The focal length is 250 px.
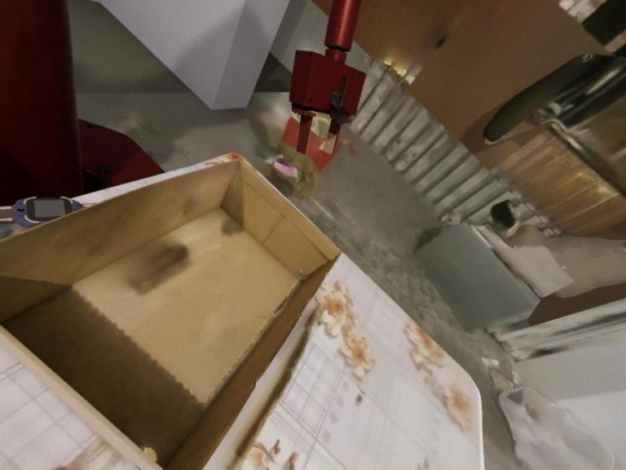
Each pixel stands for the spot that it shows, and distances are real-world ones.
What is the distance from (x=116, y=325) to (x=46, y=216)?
0.161 m

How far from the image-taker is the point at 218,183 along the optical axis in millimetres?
408

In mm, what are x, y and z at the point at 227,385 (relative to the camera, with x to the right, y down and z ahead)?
(-108, 191, 317)

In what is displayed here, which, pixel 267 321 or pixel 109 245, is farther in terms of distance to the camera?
pixel 267 321

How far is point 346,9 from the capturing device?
0.378 meters

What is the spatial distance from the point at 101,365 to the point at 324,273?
0.276 metres

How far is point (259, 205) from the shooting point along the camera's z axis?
0.430 meters

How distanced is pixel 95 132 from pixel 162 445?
0.825 meters

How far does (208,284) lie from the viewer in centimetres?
37.9

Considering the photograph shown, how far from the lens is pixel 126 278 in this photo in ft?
1.065

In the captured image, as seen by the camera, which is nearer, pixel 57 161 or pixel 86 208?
pixel 86 208

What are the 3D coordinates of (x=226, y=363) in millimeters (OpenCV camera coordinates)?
(-115, 170, 331)

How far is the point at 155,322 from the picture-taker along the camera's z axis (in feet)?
1.029

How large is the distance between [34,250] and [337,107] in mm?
429

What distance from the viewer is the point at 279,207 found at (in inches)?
16.27

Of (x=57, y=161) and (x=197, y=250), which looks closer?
(x=197, y=250)

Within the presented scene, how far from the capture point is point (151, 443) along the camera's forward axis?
0.253 metres
